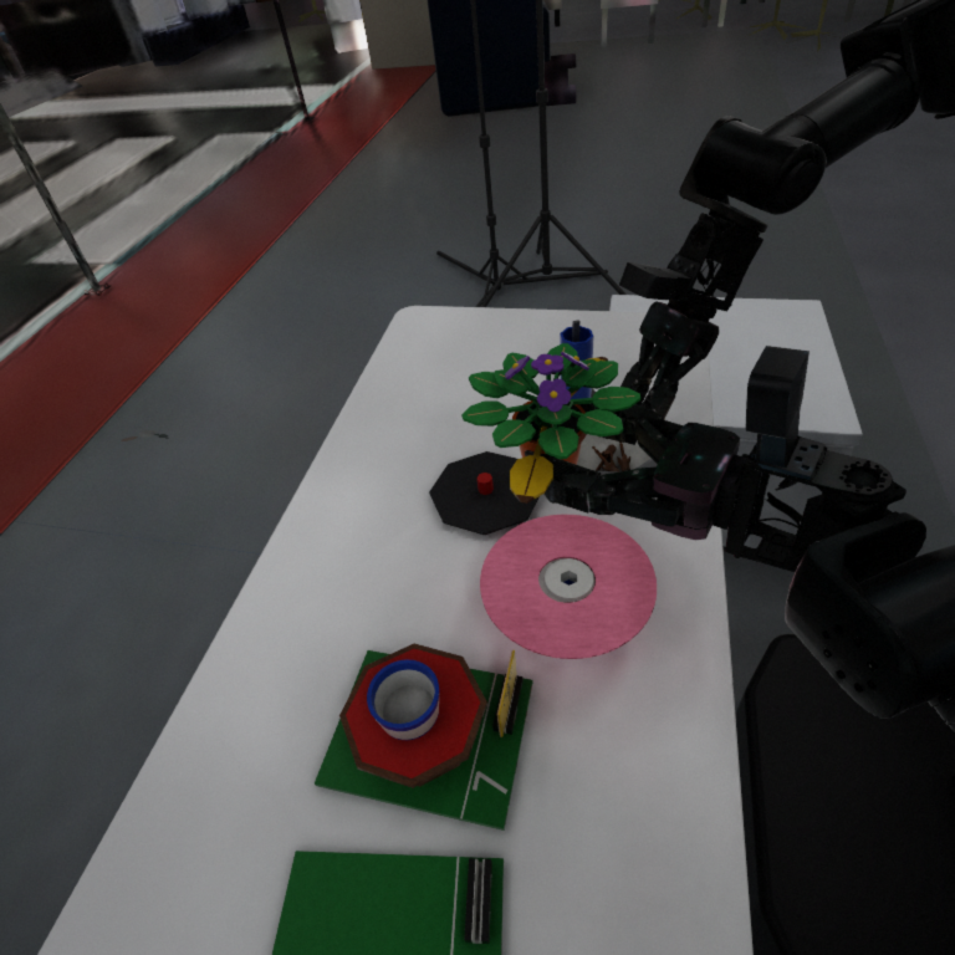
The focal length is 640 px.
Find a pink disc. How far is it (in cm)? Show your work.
Pixel: (573, 623)
Endpoints: (479, 586), (656, 586)
Apparent size = 656 - 479 = 177 px
True size ~ 19.4 cm
Distance = focal length * true size / apparent size = 640 * 19.4 / 177 = 70.1 cm
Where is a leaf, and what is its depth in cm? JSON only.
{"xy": [529, 484], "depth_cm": 51.5}
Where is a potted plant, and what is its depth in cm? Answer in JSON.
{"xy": [525, 427], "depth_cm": 53.2}
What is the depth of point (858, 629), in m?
0.38
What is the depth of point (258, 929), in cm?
56.3
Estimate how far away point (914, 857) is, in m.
0.95
